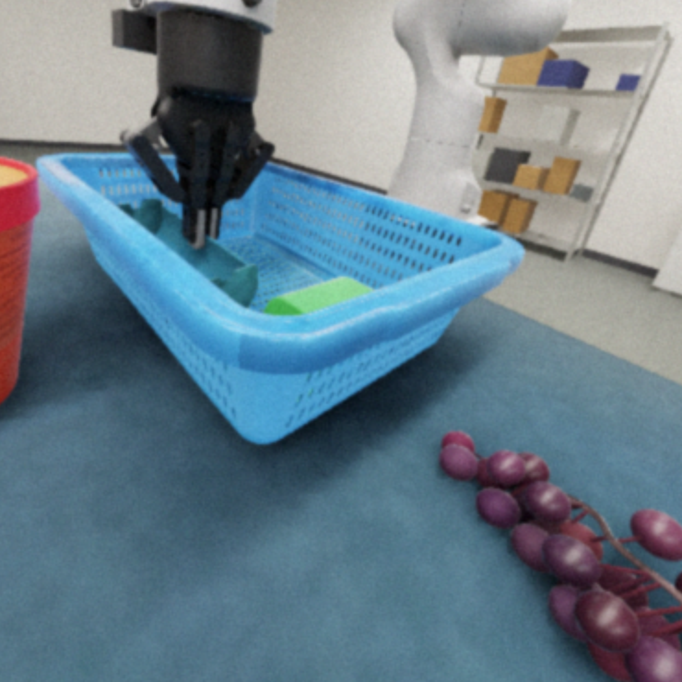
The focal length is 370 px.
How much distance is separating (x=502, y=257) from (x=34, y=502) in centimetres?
28.0

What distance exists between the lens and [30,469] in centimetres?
17.6

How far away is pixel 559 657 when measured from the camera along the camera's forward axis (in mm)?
179

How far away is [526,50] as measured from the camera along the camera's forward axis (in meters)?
0.484

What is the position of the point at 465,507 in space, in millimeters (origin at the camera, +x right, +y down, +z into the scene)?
(56, 72, 219)

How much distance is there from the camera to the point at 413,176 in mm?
599

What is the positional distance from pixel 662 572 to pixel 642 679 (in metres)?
0.071

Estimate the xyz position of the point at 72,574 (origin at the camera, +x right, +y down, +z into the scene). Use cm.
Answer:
(-10.2, 8.0, 15.3)

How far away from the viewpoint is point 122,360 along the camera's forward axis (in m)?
0.242

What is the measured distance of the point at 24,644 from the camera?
13.6 centimetres

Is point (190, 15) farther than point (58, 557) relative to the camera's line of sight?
Yes

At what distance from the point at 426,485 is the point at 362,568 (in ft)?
0.187

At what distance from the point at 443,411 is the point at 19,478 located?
23.4cm

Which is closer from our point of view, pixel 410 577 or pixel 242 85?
pixel 410 577

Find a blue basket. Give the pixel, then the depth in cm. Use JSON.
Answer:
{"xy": [231, 360], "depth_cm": 12.8}

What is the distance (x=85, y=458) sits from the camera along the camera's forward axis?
18.6 cm

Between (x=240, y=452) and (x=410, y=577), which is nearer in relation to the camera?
(x=410, y=577)

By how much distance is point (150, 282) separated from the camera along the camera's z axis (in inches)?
5.58
